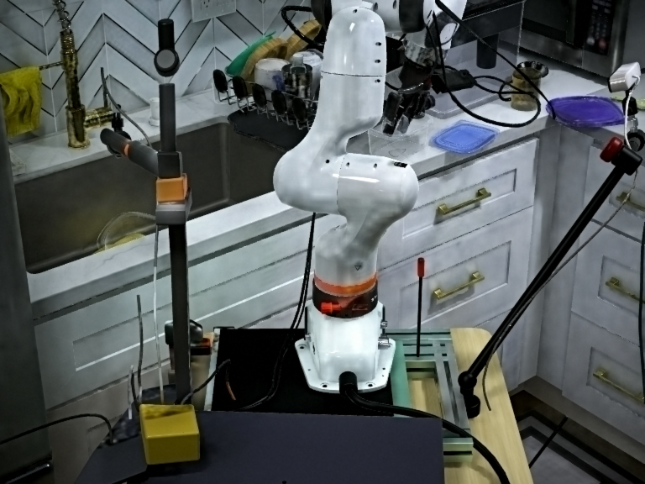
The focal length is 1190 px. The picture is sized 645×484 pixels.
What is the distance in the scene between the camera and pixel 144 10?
2778mm

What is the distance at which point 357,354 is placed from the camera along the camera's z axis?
2.09 m

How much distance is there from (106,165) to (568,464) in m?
1.44

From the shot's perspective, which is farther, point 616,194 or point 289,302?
point 616,194

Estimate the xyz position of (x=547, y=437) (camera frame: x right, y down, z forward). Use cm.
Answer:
(61.0, 53.0, 324.0)

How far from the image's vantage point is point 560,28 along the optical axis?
3062 mm

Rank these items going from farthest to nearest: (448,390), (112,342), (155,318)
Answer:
(112,342)
(448,390)
(155,318)

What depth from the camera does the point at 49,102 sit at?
2.71m

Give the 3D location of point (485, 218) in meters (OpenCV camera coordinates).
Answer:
(0.392, -0.057, 2.863)

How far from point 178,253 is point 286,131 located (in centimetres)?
94.8

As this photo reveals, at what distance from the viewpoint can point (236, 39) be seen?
2979 mm

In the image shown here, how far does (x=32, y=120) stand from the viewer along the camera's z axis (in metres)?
2.56

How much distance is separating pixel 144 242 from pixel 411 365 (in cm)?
56.4

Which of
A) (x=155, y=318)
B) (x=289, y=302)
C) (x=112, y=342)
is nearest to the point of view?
(x=155, y=318)

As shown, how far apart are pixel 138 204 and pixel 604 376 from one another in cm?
125.6

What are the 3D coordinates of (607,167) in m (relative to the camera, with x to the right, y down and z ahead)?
(0.675, -0.176, 2.823)

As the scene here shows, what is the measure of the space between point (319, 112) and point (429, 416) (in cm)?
54.8

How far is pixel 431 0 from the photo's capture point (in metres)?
2.03

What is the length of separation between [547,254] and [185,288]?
1.46 metres

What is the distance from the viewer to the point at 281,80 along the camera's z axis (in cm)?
265.8

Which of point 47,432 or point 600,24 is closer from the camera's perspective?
point 47,432

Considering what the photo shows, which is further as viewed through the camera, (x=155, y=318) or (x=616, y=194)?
(x=616, y=194)

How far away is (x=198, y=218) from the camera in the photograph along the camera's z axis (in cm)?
238.2
